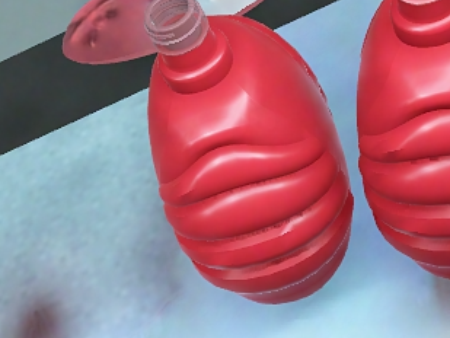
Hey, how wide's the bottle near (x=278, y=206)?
approx. 8.5 centimeters
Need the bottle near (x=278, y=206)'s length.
approx. 13.5 centimeters
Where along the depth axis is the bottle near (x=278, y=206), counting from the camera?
approx. 38.7 centimeters
